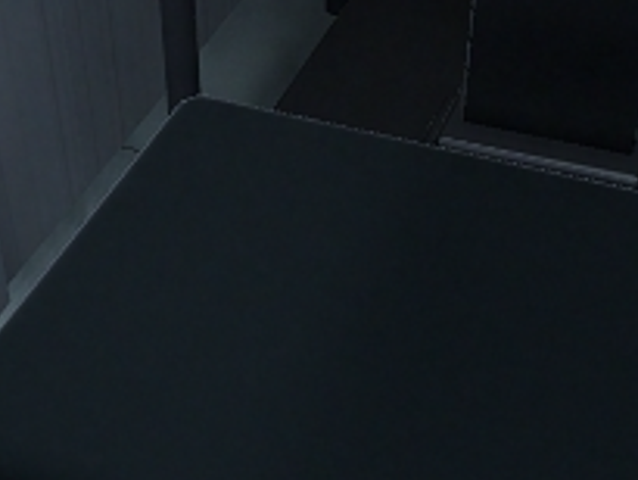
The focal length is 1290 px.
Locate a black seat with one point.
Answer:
(259, 282)

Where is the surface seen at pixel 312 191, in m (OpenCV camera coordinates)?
(-0.004, -0.033, 0.907)

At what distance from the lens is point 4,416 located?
0.738 meters

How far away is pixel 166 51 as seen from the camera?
4.754ft

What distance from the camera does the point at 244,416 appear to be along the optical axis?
0.740 meters

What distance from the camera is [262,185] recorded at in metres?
0.912

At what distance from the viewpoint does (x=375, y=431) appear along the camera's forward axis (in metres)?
0.732

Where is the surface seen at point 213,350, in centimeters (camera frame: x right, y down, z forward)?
(-6.4, 6.8, 78.2)

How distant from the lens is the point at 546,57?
1.026m

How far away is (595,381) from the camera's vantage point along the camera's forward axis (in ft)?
2.512

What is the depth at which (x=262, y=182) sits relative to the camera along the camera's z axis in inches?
36.01
